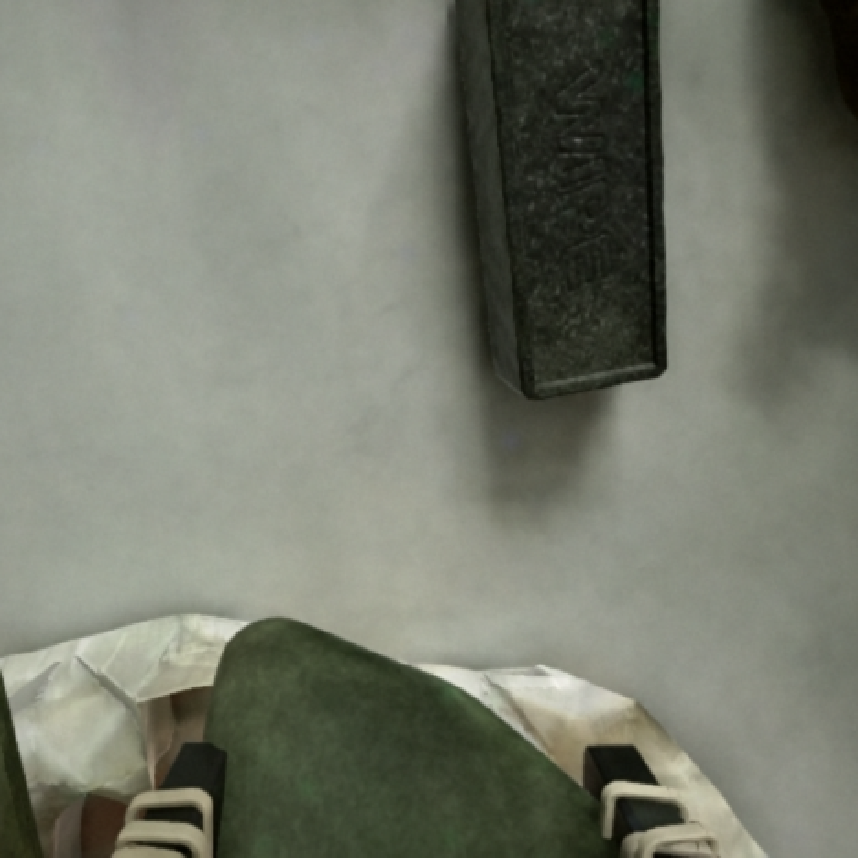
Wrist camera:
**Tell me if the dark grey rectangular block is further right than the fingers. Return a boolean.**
true

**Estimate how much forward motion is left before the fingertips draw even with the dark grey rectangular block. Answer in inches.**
4

